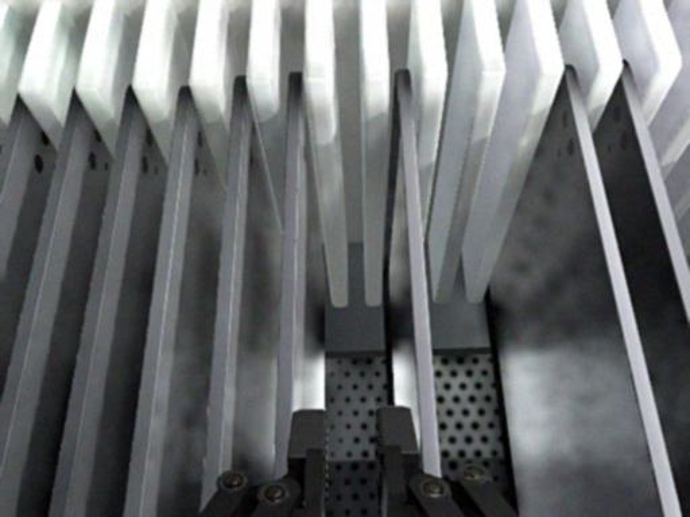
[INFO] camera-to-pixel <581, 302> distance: 27.2 cm
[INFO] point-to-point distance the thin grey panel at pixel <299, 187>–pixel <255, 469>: 11.6 cm
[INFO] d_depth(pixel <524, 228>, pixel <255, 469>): 8.3 cm
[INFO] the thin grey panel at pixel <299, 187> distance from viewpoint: 25.5 cm
